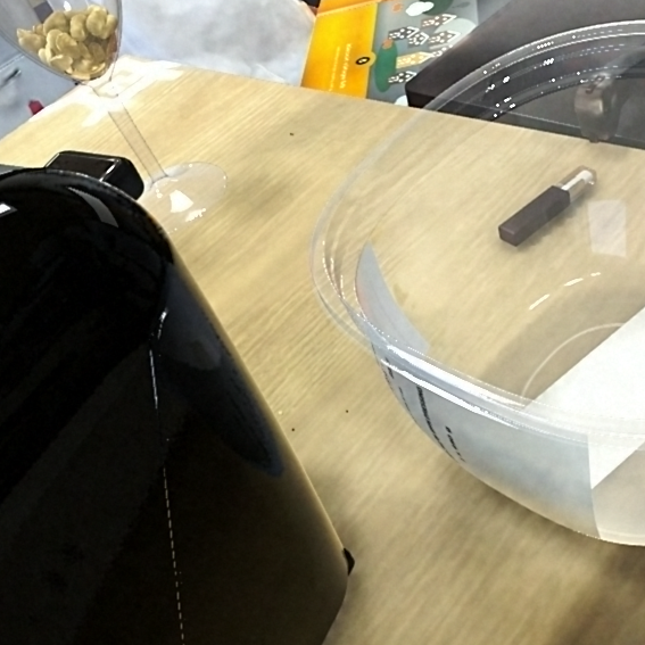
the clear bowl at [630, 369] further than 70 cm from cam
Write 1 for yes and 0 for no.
0
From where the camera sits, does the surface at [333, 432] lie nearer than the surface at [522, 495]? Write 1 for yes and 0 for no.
0
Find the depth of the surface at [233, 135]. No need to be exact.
57 cm
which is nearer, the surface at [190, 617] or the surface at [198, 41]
the surface at [190, 617]
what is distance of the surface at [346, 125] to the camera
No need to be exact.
53 cm
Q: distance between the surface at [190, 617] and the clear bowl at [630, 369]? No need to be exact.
21 cm
